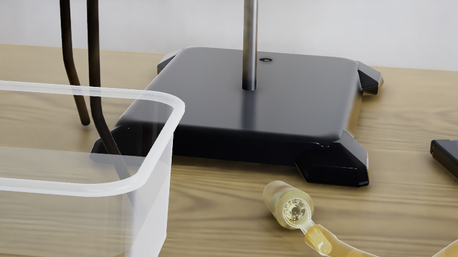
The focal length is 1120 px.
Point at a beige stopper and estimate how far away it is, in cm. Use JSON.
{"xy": [291, 215], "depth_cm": 52.7}
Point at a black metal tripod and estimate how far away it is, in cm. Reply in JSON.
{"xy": [92, 17], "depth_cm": 54.4}
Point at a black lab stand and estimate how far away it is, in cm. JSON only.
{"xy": [299, 110], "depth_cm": 65.5}
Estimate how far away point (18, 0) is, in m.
0.88
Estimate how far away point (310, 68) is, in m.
0.75
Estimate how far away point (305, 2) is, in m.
0.85
